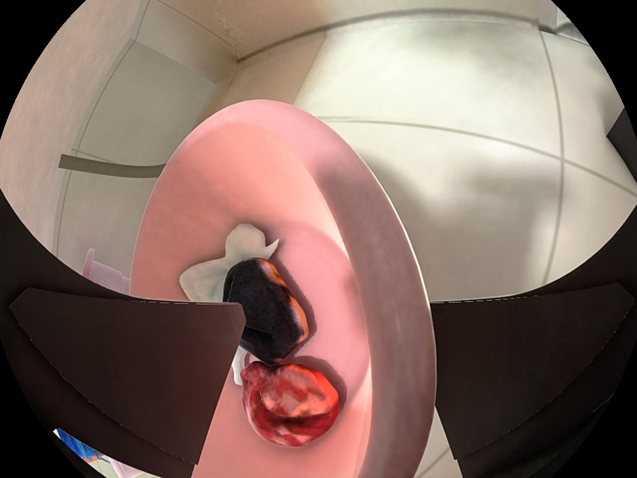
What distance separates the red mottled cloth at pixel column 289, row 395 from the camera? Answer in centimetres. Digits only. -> 13.9
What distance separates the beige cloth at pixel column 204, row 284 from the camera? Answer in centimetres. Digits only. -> 23.7
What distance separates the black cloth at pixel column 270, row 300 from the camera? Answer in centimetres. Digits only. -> 18.0
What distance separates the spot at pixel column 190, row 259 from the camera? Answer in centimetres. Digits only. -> 24.2
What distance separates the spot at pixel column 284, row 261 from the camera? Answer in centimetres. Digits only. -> 22.4
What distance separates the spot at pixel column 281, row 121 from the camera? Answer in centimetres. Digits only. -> 8.2
